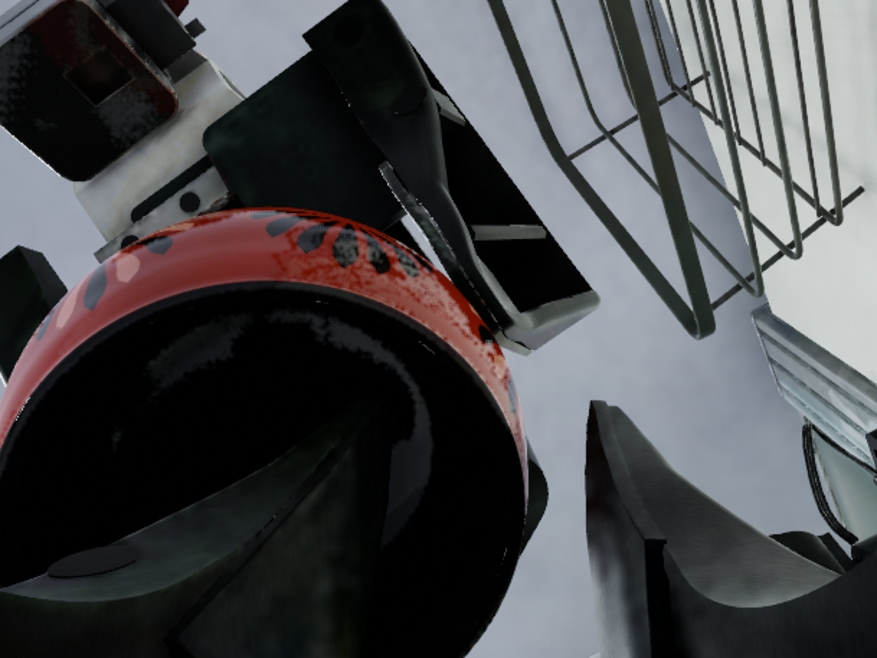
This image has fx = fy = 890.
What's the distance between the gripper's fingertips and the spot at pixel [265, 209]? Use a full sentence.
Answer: The spot at pixel [265, 209] is located 4.6 cm from the end effector's fingertips.
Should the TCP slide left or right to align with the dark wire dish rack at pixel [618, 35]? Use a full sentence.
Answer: Measured against the claw, the dark wire dish rack lies right.
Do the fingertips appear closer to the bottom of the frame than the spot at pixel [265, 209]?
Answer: Yes.
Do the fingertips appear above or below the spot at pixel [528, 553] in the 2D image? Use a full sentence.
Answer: The fingertips appear above the spot at pixel [528, 553] in the 2D image.
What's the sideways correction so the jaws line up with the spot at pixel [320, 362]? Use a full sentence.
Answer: I need to move sideways to line up with the spot at pixel [320, 362], and the move is 3.4 cm left.
